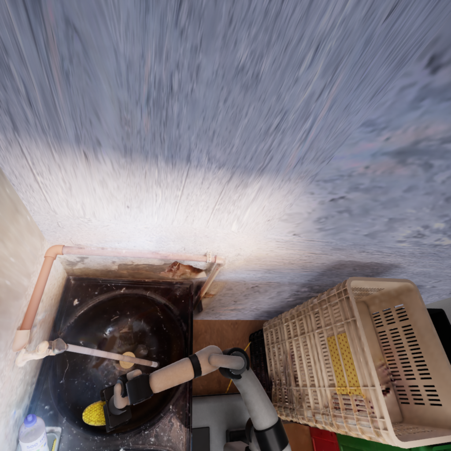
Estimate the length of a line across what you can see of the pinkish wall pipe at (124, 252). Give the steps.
Real span ≈ 46.5 cm
Edge pixels: (62, 249), (208, 258)
Span in the image = √((208 - 62)² + (258 - 249)²) = 146 px
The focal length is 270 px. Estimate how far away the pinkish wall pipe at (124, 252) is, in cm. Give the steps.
Distance = focal length × real span / span in the image = 270 × 46.5 / 146 = 86.0 cm
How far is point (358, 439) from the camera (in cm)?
136.9
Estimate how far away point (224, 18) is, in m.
0.347
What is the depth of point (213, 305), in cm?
159.3
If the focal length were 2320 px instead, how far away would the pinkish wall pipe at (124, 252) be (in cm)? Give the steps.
Distance = focal length × real span / span in the image = 2320 × 46.5 / 146 = 738.9 cm
